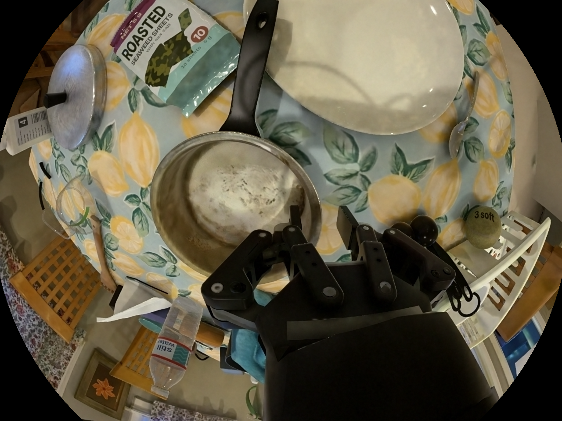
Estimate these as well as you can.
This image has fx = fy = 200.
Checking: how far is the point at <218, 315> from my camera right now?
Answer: 81 mm.
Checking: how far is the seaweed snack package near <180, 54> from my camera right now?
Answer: 110 mm.
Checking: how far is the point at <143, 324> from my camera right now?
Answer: 378 mm.
